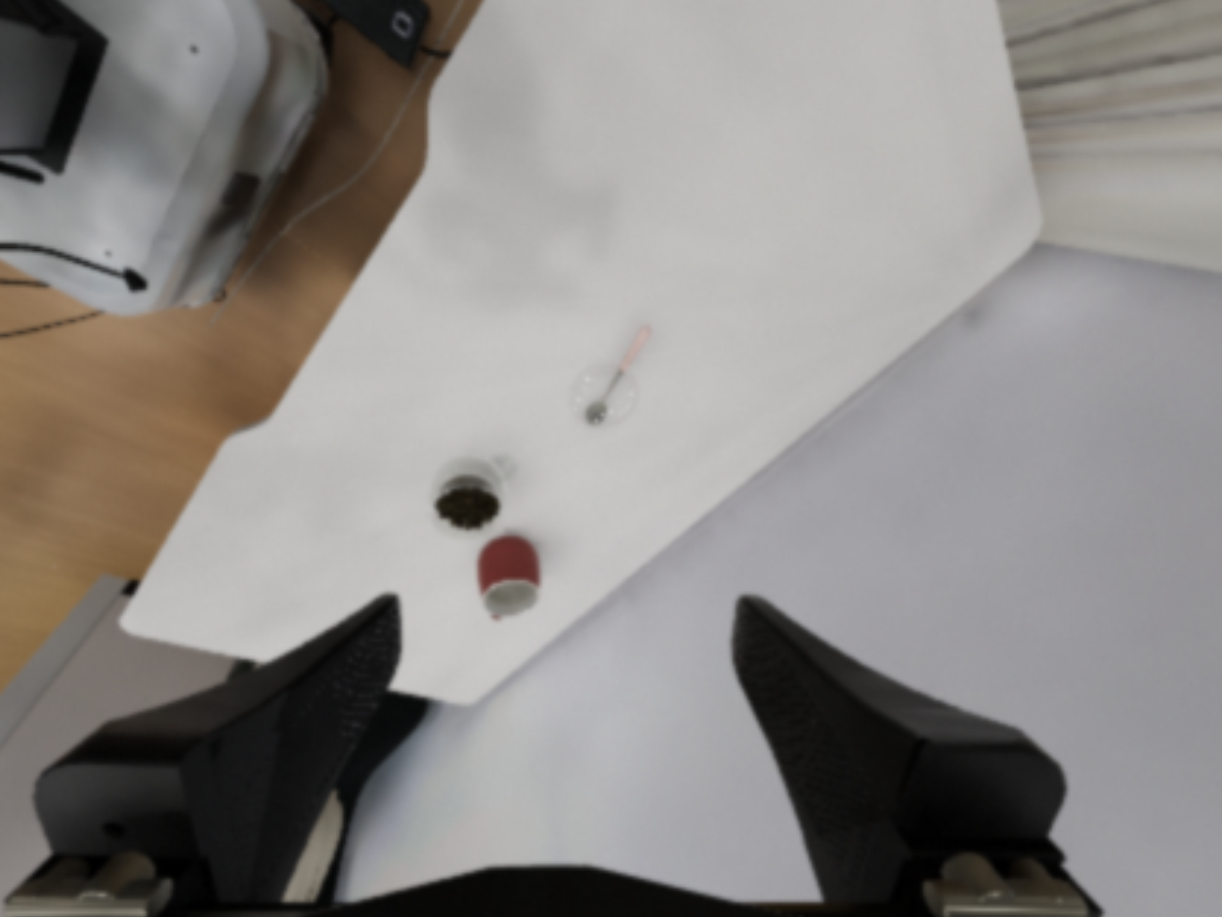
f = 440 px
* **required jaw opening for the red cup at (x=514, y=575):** 9 cm
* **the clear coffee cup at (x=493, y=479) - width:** 9 cm
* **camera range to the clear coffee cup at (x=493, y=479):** 51 cm
